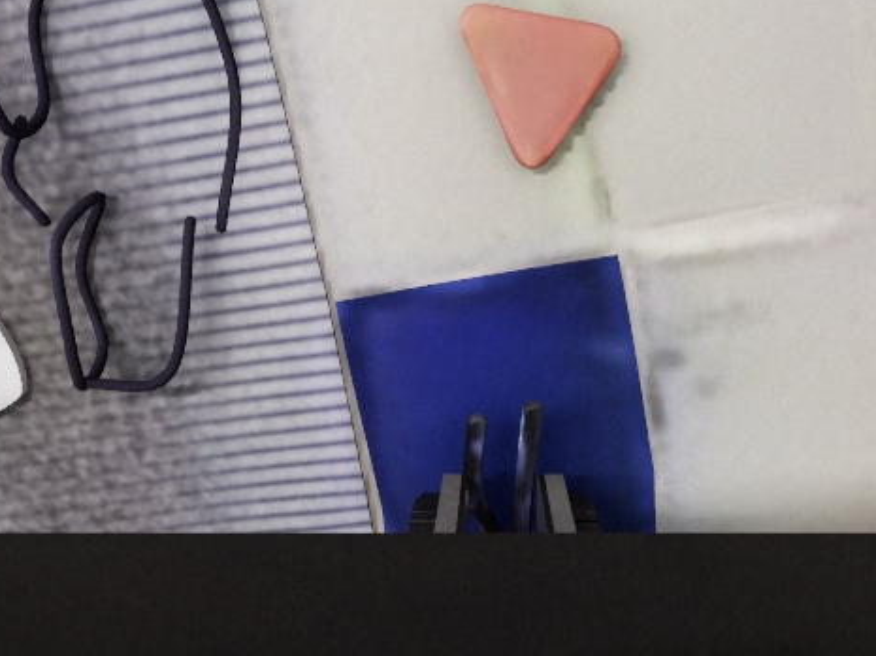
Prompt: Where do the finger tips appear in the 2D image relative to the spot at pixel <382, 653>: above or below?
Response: The finger tips appear above the spot at pixel <382, 653> in the 2D image.

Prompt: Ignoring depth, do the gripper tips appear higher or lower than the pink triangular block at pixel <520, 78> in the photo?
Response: The gripper tips are lower in the photo.

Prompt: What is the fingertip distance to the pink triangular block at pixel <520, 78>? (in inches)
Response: That's about 4.6 in.

